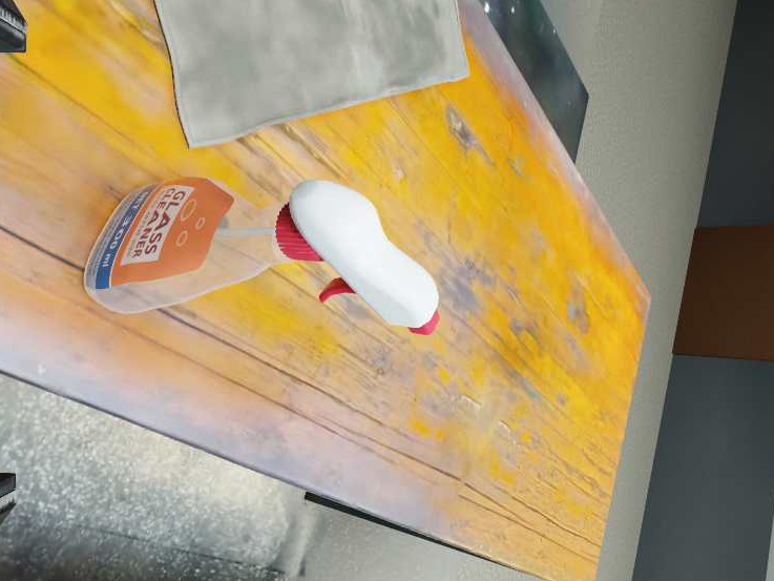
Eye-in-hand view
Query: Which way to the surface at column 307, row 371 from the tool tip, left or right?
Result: right
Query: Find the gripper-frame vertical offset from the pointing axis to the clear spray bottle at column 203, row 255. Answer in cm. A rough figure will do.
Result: 2 centimetres up
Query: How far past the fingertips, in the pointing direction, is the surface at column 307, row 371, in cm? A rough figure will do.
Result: around 44 centimetres
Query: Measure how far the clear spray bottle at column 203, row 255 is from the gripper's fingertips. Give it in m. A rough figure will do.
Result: around 0.20 metres
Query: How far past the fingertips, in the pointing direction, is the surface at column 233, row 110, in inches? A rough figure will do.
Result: around 14 inches
